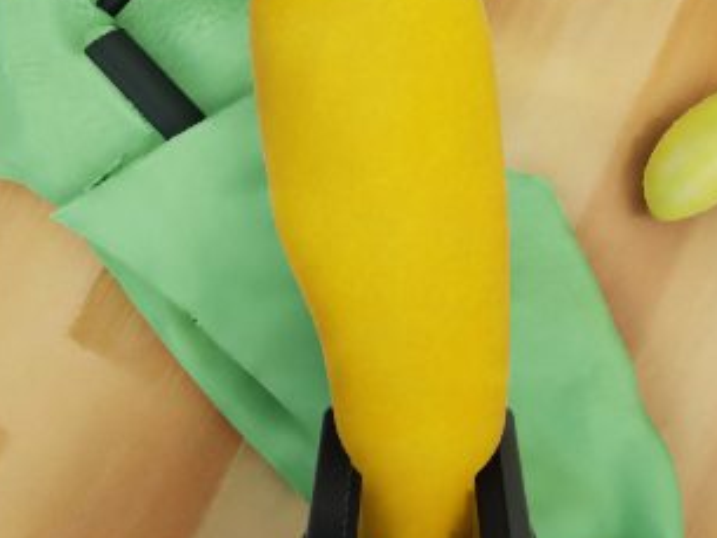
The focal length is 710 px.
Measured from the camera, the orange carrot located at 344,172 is 4 in away.
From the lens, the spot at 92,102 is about 8 in away.
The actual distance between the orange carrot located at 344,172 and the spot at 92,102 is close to 5 in.
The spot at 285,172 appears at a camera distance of 4 in.
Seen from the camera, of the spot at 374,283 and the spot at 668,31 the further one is the spot at 668,31.
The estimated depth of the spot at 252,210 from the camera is 7 in.
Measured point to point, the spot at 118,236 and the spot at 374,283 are 5 in apart.
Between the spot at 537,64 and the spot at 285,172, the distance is 5 in.
